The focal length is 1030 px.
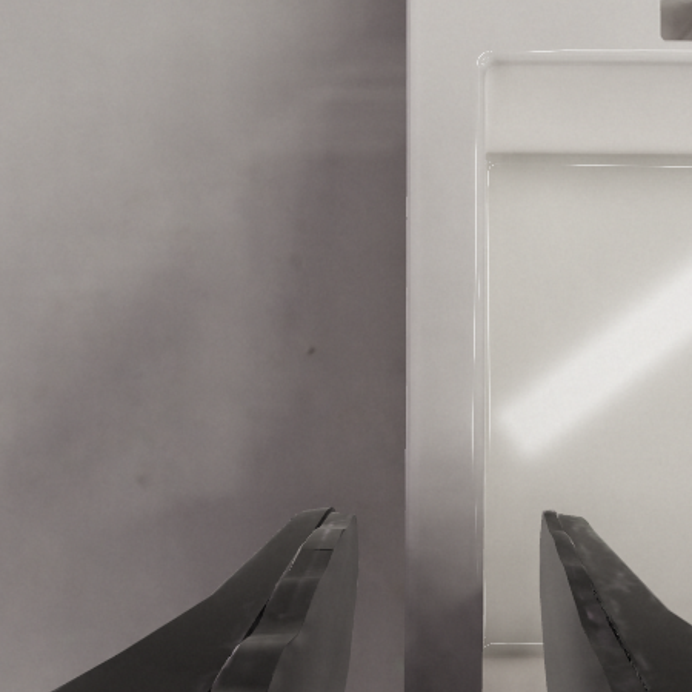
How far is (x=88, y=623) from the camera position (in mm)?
214

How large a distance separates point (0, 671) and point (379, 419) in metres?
0.089

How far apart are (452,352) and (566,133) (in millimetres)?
65

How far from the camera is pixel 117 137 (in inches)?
8.21

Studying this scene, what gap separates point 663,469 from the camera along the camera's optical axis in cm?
19.8

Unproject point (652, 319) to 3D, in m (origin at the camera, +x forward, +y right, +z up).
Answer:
(0.196, 0.060, 0.005)

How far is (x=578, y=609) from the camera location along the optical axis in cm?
10.5

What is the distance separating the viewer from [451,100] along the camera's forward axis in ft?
0.405

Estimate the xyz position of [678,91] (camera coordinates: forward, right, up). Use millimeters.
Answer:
(137, 46, 35)

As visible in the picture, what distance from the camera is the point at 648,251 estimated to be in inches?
7.70

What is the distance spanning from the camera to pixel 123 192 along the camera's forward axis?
0.685 feet

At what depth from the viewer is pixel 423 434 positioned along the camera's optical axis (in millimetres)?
126

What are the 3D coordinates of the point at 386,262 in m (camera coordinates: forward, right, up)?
(0.204, 0.009, 0.017)

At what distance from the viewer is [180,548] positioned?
21.1cm
